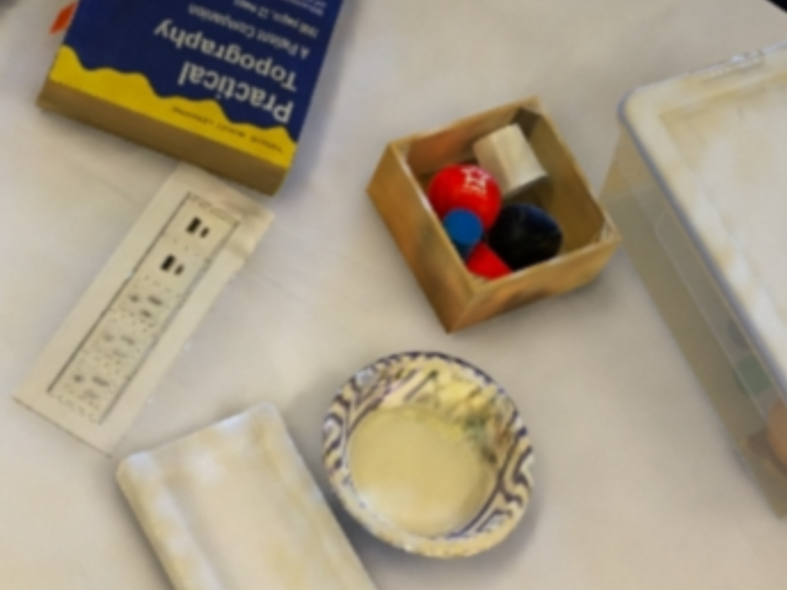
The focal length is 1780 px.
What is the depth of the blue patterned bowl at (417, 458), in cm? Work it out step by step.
Physical span ≈ 14.9 cm
Edges: (322, 455), (532, 455)
Span in pixels = 532 - 322 = 210 px
Distance = focal length * physical span / span in pixels = 1780 * 14.9 / 210 = 126.3 cm
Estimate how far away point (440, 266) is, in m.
1.272
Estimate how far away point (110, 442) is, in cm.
120.2
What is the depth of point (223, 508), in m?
1.183
